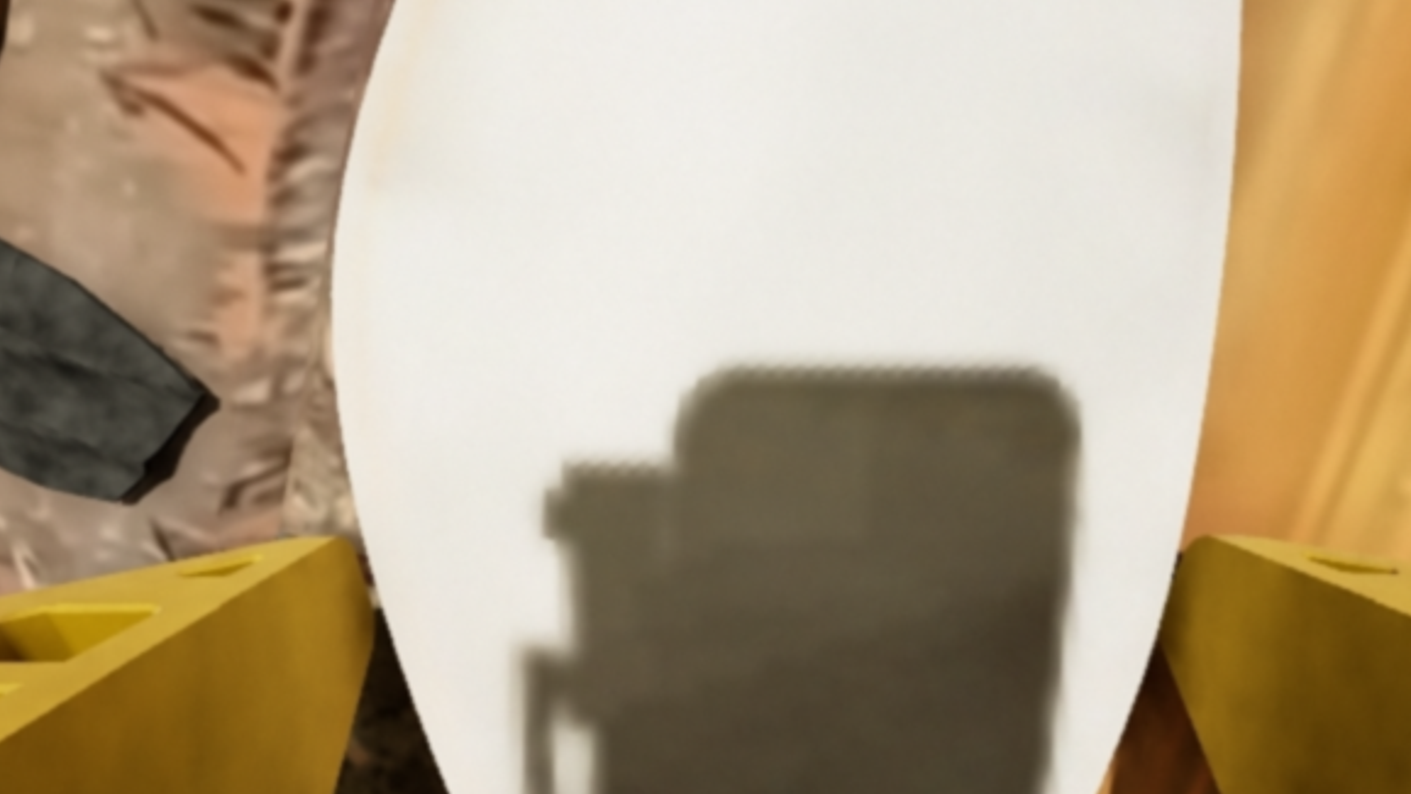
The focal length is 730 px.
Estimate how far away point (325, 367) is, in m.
0.10
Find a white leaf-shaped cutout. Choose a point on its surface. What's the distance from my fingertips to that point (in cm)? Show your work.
Where the fingertips would meet: pixel (774, 573), depth ≈ 8.0 cm
White leaf-shaped cutout: pixel (731, 235), depth ≈ 7.1 cm
Ahead = object depth - fingertip depth = 7.1 - 8.0 = -0.9 cm
Right of the fingertips ≈ -0.5 cm
Down from the fingertips ≈ -3.4 cm
Total distance = sqrt(ahead^2 + right^2 + down^2) = sqrt((-0.9)^2 + (-0.5)^2 + (-3.4)^2) = 3.6 cm
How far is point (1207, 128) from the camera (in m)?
0.07
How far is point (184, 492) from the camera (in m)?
0.10
